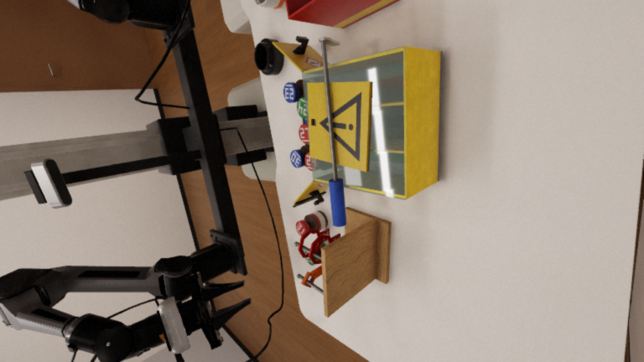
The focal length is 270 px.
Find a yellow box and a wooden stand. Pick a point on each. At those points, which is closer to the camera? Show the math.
Yellow box: pixel (417, 147), depth ≈ 31.6 cm
Wooden stand: pixel (347, 255), depth ≈ 41.9 cm
Comparison: 31.6 < 41.9
Closer: yellow box
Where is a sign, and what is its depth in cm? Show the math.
Location: (350, 152)
Edges: (351, 82), (351, 168)
Span in the image = 168 - 82 = 86 px
True span ≈ 10.6 cm
Distance from the camera = focal length × true span / span in the image = 270 × 10.6 / 86 = 33.3 cm
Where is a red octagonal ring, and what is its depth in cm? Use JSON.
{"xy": [316, 261], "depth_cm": 42.7}
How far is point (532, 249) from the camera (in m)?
0.313
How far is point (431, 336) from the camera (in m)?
0.450
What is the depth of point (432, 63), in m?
0.314
